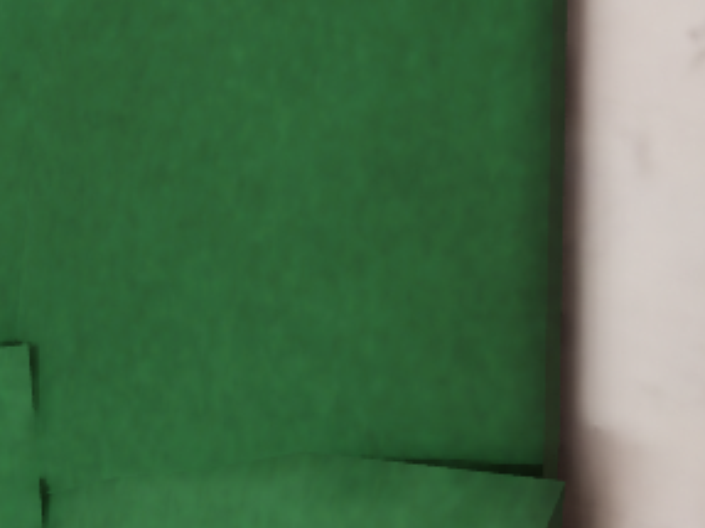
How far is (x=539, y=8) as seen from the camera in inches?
6.13

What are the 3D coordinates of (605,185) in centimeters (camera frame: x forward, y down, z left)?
(15.8, -1.0, -3.1)

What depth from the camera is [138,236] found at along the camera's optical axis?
0.581 feet

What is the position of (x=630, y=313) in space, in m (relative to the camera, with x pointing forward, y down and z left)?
(0.155, 0.006, -0.033)

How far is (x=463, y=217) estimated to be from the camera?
0.158 metres

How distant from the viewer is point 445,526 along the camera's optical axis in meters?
0.150

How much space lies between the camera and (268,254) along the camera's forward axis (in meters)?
0.168

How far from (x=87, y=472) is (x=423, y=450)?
0.049 metres

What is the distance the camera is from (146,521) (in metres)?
0.172

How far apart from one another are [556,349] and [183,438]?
5.1cm

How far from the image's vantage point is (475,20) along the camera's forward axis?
159 millimetres

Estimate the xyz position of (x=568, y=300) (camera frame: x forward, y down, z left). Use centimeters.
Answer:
(15.9, 0.4, -2.6)

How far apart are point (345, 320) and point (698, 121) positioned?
0.162 ft

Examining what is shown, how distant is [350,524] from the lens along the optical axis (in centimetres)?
15.6

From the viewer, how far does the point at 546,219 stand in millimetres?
153
